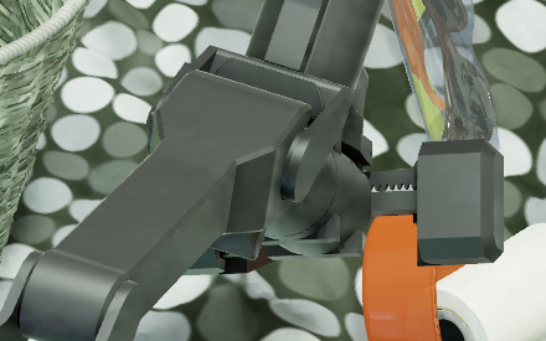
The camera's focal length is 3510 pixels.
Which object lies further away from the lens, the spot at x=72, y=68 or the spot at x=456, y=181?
spot at x=72, y=68
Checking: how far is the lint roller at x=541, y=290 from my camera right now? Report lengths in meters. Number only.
1.98
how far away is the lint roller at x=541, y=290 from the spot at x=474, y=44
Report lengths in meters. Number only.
0.28
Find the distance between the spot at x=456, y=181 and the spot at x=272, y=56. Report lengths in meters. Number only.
0.14
